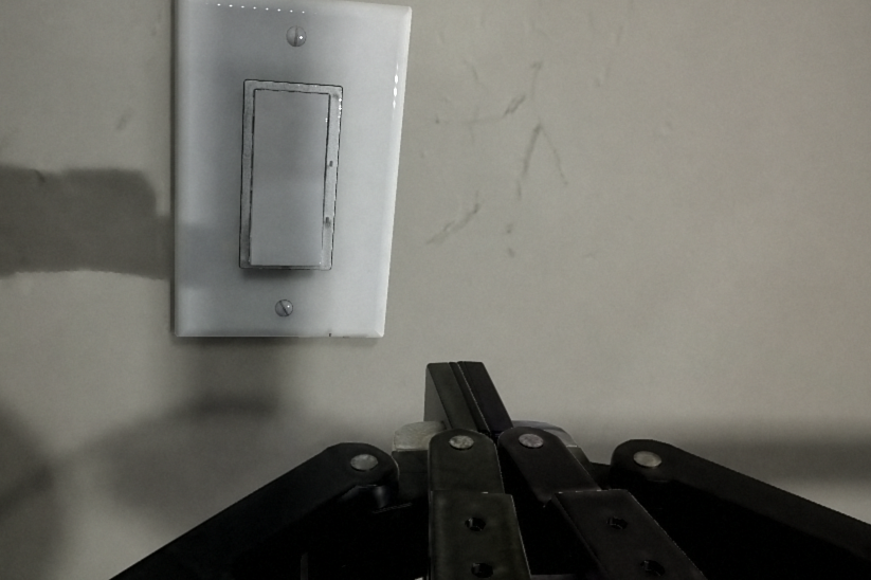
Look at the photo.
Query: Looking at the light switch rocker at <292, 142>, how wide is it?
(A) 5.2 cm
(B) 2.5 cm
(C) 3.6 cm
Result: (B)
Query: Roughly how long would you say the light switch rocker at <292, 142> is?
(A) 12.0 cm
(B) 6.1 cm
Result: (B)
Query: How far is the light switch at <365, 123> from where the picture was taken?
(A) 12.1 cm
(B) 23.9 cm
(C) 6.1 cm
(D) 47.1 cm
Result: (B)
